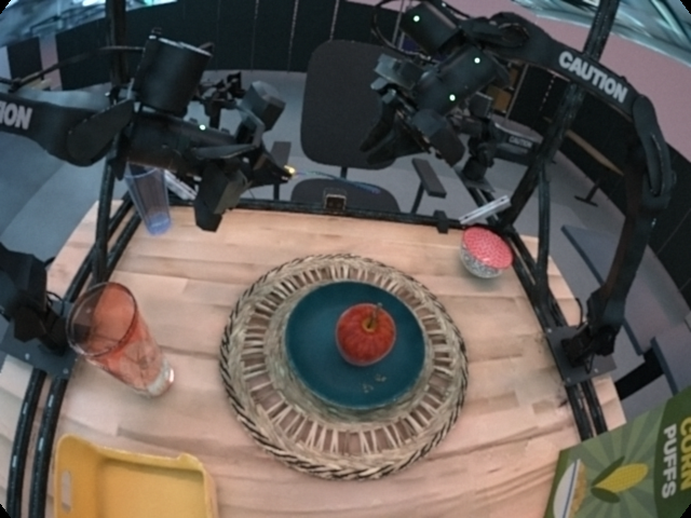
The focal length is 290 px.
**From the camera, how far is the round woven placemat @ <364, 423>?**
Roughly 0.335 m.

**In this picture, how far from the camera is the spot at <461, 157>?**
Maybe 0.278 m.

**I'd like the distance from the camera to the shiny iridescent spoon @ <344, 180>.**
The depth is 0.394 m.

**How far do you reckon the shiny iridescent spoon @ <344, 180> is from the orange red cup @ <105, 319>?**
I'd say 0.359 m.

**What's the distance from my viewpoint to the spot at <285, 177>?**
It's roughly 0.361 m from the lens.

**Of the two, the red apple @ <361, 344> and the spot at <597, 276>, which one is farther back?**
My answer is the spot at <597, 276>.

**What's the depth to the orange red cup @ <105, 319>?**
About 0.253 m from the camera.

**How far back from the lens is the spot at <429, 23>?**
That's 0.252 m.

